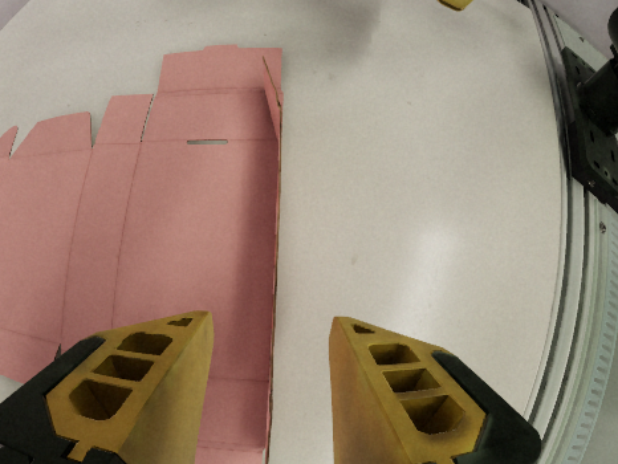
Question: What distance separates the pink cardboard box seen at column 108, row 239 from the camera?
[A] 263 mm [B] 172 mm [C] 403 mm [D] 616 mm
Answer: B

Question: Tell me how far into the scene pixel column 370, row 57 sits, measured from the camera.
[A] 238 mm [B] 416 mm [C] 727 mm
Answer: A

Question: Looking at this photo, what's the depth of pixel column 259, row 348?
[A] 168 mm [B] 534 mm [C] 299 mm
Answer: A

